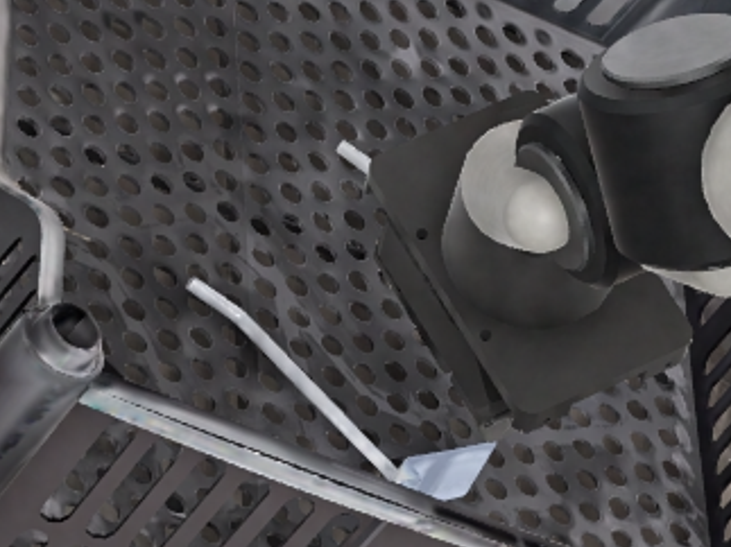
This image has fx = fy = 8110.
> Is it the spot at column 132, row 35 or the spot at column 693, row 123 that's closer to the camera?
Looks like the spot at column 693, row 123.
> Can you tell me which is farther away, the spot at column 263, row 102 or the spot at column 727, row 82?
The spot at column 263, row 102, it's more distant.
> distance from camera to the metal hook located at column 415, row 473?
2.63 m from the camera.
